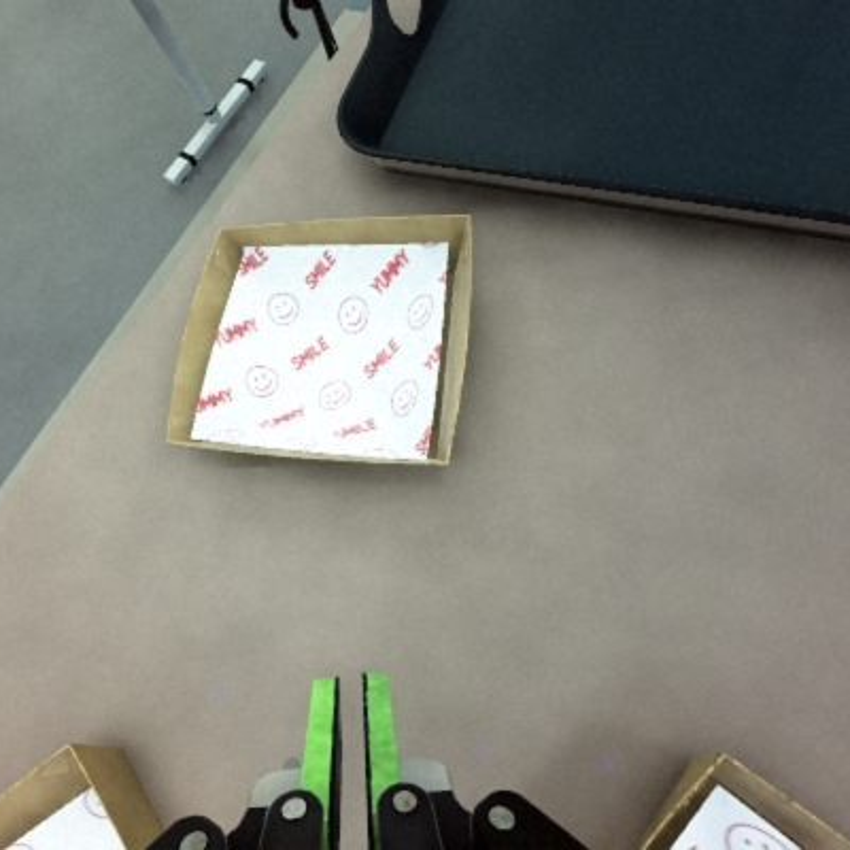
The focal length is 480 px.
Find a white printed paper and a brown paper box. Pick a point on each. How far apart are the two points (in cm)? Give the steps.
White printed paper: pixel (294, 381), depth ≈ 26.8 cm
Brown paper box: pixel (207, 311), depth ≈ 26.6 cm
Offset across the image ≈ 6.2 cm
Depth offset = 26.8 − 26.6 = 0.2 cm
Total distance = √(offset across the image² + depth offset²) = √(6.2² + 0.2²) = 6.2 cm
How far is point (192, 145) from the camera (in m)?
1.63
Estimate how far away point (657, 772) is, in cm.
18.4
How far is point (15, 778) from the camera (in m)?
0.24
